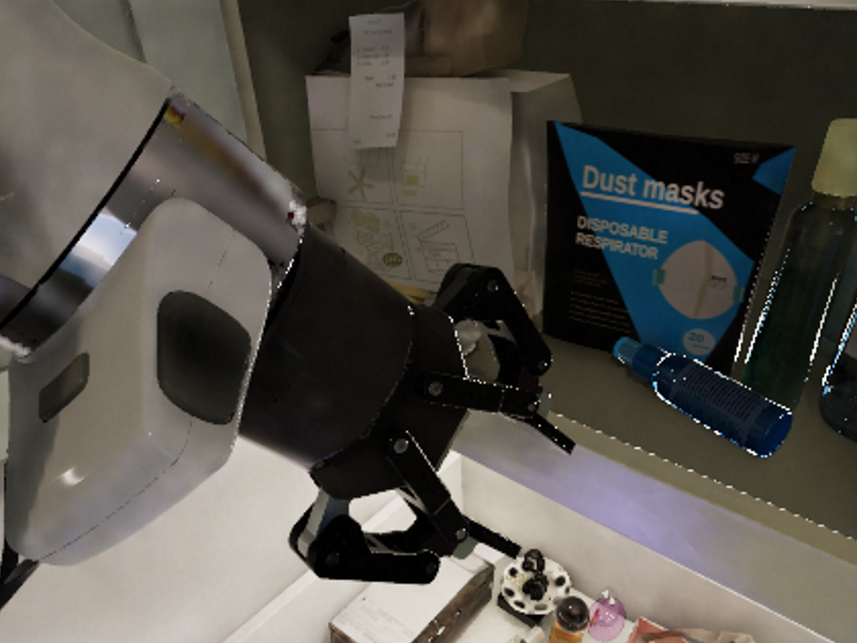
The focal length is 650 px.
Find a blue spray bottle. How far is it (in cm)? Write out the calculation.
Pixel: (725, 401)
Edge pixels: (653, 369), (784, 438)
Size in the image = √((784 − 653)² + (438 − 369)²) = 148 px
Real size ≈ 8.7 cm
Distance from the camera = focal length × real size / size in the image = 650 × 8.7 / 148 = 38.2 cm
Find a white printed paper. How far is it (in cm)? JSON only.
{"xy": [378, 629], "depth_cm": 81.4}
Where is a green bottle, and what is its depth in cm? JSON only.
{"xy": [796, 309], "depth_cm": 37.5}
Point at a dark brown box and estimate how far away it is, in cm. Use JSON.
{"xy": [443, 641], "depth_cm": 83.2}
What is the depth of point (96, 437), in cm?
13.9
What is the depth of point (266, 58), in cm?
49.0
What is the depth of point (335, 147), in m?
0.509
